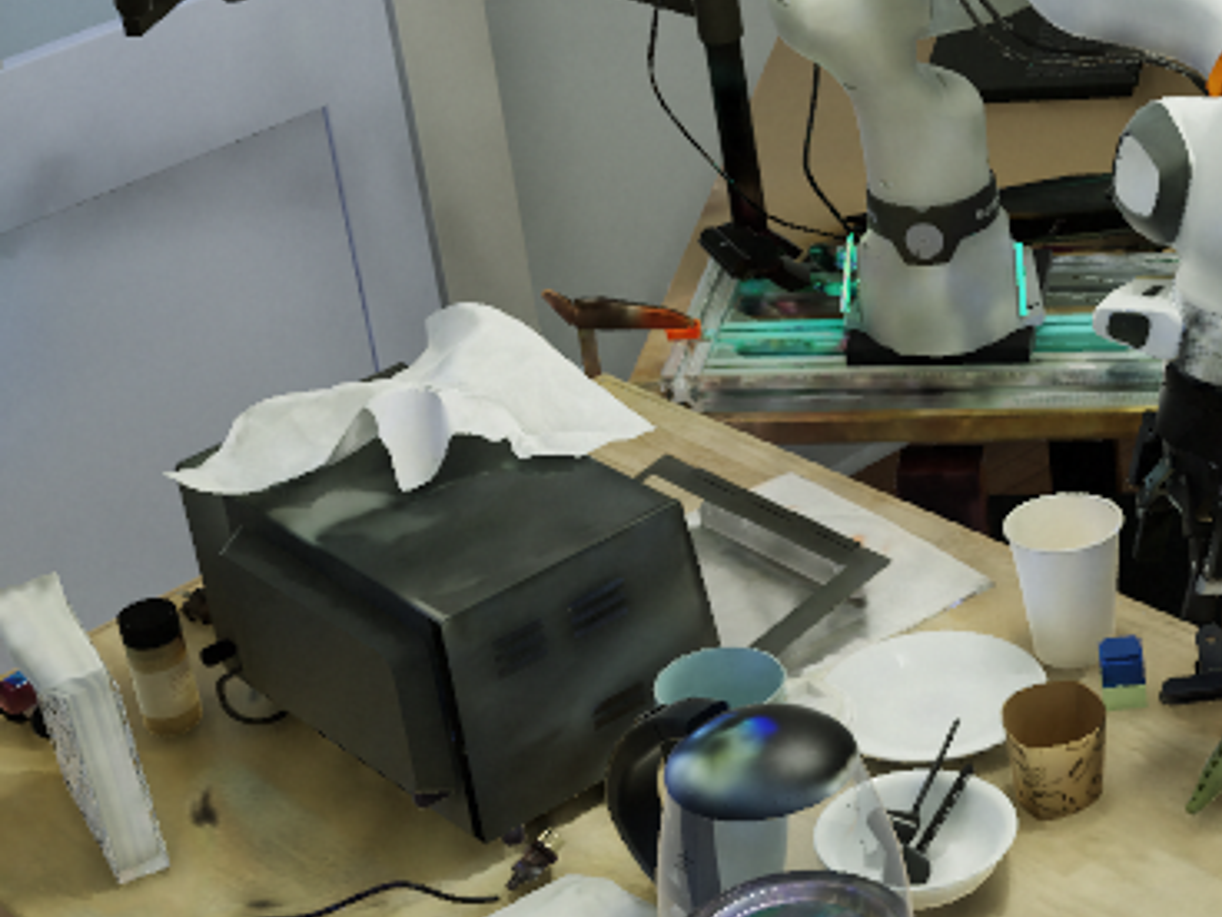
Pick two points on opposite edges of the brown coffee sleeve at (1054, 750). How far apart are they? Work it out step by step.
Real size ≈ 6.9 cm
Opposite edges: (1006, 750), (1105, 750)
Size in the image = 1105 - 1006 = 99 px
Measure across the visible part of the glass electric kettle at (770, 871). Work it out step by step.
Real size ≈ 15.6 cm
Opposite edges: (657, 911), (892, 829)
Size in the image = sqrt((892 - 657)^2 + (911 - 829)^2) = 249 px
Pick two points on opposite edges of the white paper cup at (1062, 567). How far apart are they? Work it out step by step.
Real size ≈ 12.9 cm
Opposite edges: (1062, 495), (1062, 666)
Size in the image = 666 - 495 = 171 px
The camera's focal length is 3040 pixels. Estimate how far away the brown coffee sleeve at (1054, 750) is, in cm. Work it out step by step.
Distance from the camera = focal length * real size / size in the image = 3040 * 6.9 / 99 = 211.9 cm
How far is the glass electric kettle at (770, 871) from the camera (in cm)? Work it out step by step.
Distance from the camera = focal length * real size / size in the image = 3040 * 15.6 / 249 = 190.5 cm
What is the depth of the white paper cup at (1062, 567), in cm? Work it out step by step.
Distance from the camera = focal length * real size / size in the image = 3040 * 12.9 / 171 = 229.3 cm
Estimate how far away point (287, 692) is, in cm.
223.5
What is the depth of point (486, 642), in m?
2.079
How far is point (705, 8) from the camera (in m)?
2.873
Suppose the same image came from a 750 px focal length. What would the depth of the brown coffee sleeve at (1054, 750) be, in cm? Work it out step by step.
Distance from the camera = focal length * real size / size in the image = 750 * 6.9 / 99 = 52.3 cm
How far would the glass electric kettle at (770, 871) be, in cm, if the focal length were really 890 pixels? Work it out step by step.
Distance from the camera = focal length * real size / size in the image = 890 * 15.6 / 249 = 55.8 cm
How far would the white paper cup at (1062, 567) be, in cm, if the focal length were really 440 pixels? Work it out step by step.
Distance from the camera = focal length * real size / size in the image = 440 * 12.9 / 171 = 33.2 cm
